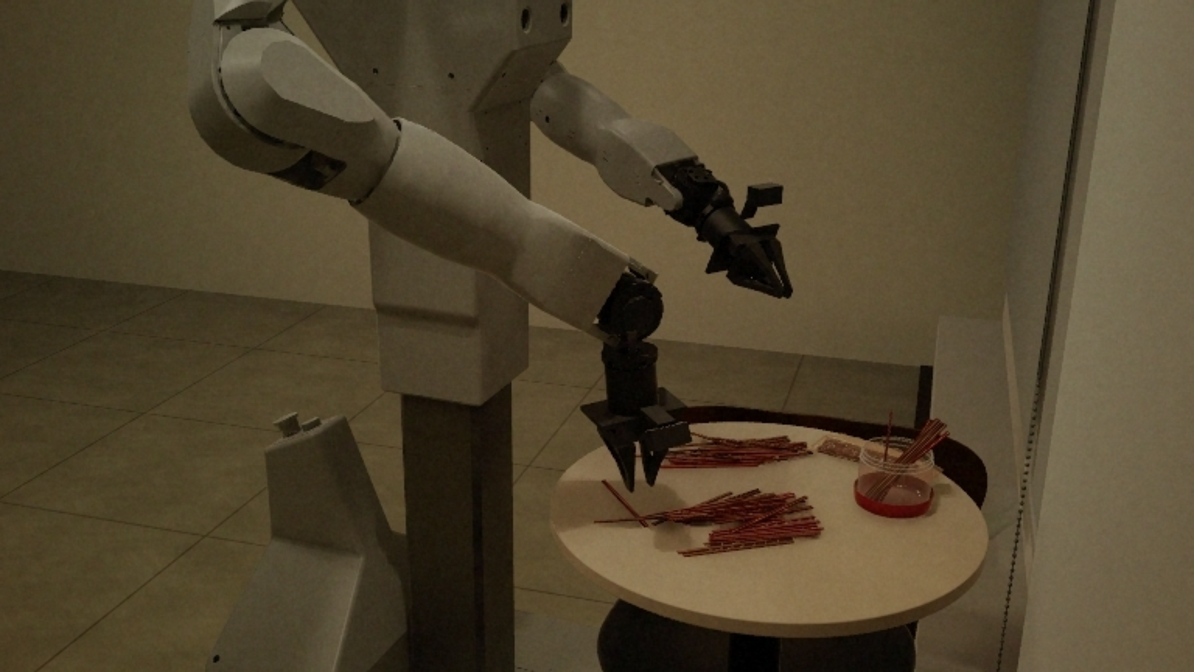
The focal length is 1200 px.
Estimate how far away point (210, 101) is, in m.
1.02
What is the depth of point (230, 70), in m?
1.02
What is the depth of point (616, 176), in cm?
172.8
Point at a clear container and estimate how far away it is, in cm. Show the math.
Location: (885, 487)
Endpoints: (857, 478), (932, 478)
Apparent span = 932 − 857 = 75 px
Real span ≈ 8.4 cm
Distance from the camera = focal length × real span ÷ apparent span = 1200 × 8.4 ÷ 75 = 134.4 cm
